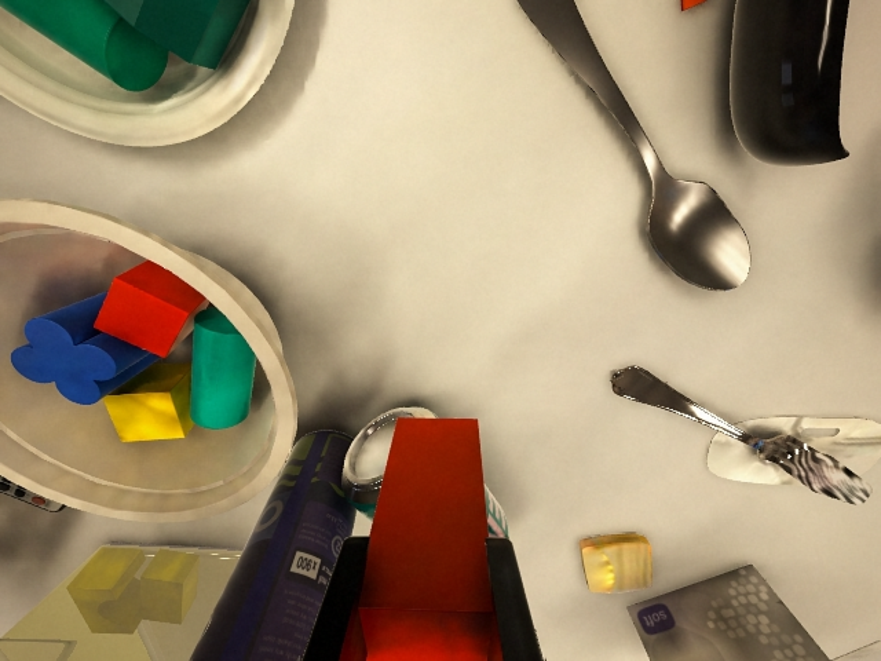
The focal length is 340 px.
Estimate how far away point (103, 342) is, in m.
0.148
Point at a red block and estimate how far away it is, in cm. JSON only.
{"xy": [424, 474], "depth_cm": 10.0}
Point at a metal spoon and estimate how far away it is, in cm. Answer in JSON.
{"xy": [679, 212], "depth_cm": 17.3}
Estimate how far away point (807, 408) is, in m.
0.232
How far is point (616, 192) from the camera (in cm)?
17.0
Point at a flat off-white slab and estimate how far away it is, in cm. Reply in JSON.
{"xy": [850, 444], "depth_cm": 24.4}
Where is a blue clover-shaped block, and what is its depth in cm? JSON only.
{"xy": [106, 357], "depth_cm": 14.7}
